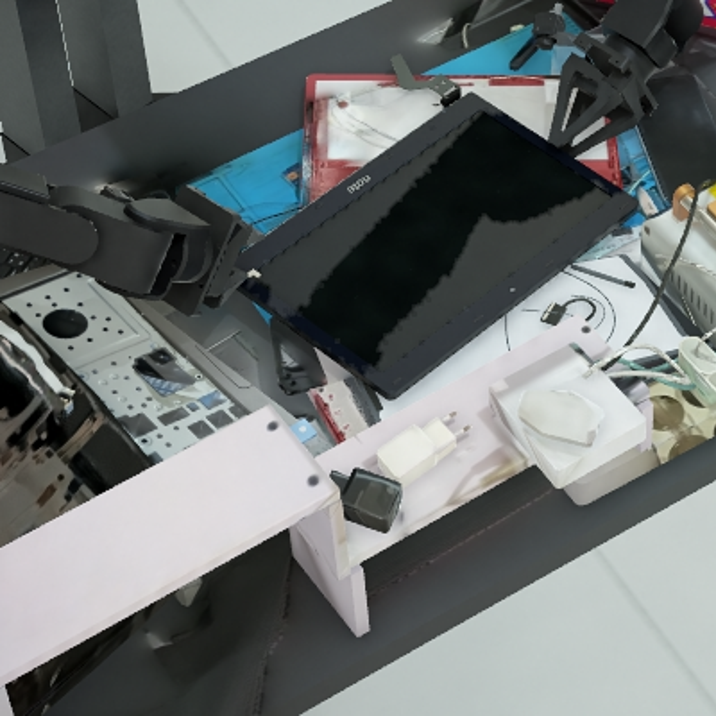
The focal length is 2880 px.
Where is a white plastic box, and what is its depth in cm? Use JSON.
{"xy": [562, 460], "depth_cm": 239.9}
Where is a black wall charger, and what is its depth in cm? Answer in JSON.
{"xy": [373, 507], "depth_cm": 237.1}
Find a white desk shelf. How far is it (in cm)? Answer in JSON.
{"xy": [237, 477], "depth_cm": 229.3}
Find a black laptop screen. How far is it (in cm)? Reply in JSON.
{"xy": [396, 247], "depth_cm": 267.9}
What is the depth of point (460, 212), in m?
2.712
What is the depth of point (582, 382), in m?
2.453
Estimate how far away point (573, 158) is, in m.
2.761
